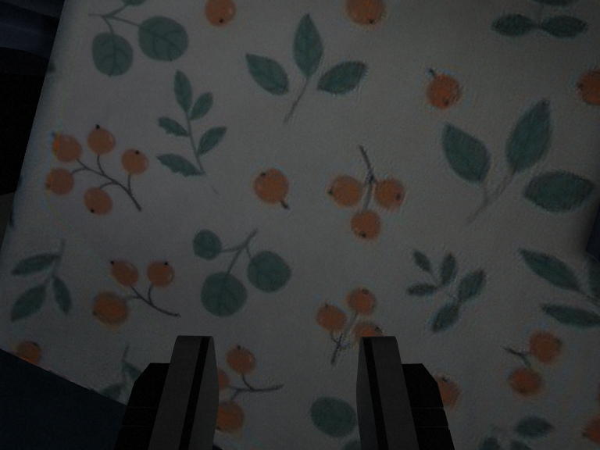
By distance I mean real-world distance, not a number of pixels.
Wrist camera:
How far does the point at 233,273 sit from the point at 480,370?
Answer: Straight line: 19.5 cm.
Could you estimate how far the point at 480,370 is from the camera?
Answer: The point at 480,370 sits about 45.5 cm away.
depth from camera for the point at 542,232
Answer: It's roughly 43.1 cm from the lens.
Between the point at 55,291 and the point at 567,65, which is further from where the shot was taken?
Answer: The point at 55,291 sits farther back.
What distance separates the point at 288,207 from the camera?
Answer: Somewhere near 44.9 cm.
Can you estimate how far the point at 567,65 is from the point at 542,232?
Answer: That's roughly 11.3 cm.
